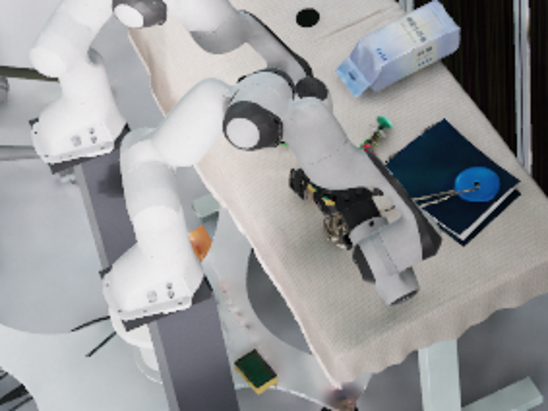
Tell me if the light blue tissue pack would slide into a 0.6 ft opening without touching the sides. Yes or no?
yes
For this image, determine the depth of the blue disc seen at <479, 177>. Answer in feet.
15 ft
Measure how far the light blue tissue pack seen at <399, 45> and the dark blue spiral notebook seen at <426, 156> are from each other. Answer in feet.
1 ft
